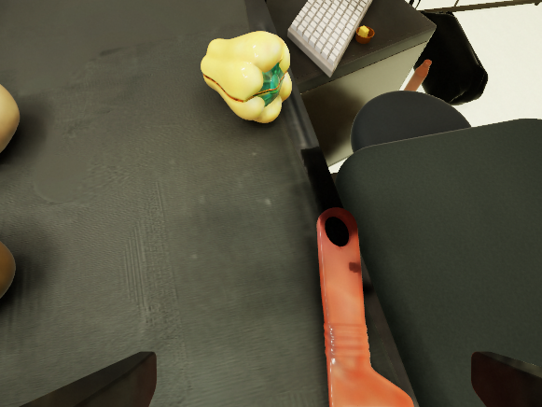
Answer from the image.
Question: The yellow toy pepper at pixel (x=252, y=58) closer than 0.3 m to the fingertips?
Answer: yes

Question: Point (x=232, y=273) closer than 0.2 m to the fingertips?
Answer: yes

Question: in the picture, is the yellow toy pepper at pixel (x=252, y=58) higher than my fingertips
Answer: yes

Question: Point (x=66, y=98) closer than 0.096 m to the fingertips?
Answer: no

